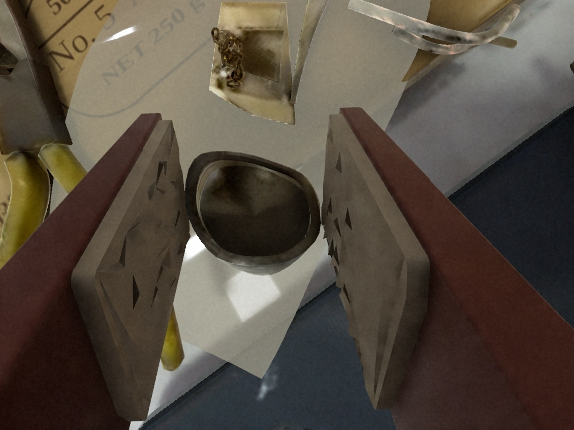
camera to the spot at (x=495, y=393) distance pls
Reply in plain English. Along the camera's viewing axis, the spot at (x=495, y=393) is 2.4 centimeters out.
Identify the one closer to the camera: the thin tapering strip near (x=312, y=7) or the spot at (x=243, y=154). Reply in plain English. Of the thin tapering strip near (x=312, y=7) and the spot at (x=243, y=154), the one in front from the camera's view is the spot at (x=243, y=154).
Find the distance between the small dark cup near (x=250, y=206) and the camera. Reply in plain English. The small dark cup near (x=250, y=206) appears at a camera distance of 7.7 centimeters.
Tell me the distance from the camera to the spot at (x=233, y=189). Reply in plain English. Relative to the camera, the spot at (x=233, y=189) sits at a depth of 7.7 centimeters.
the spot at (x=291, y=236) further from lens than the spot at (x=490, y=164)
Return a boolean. false
